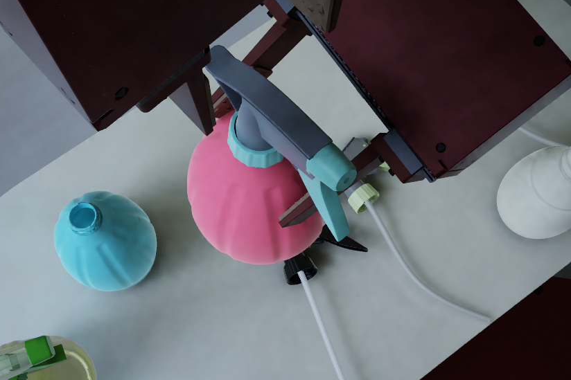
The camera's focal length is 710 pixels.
(1) Before I do anything, I need to know how wide the blue plastic bottle @ (124, 249) is.
Solution: Roughly 3.7 inches.
(2) How long would a straight line from the blue plastic bottle @ (124, 249) to the white plastic bottle @ (561, 194) be?
Solution: About 15.1 inches apart.
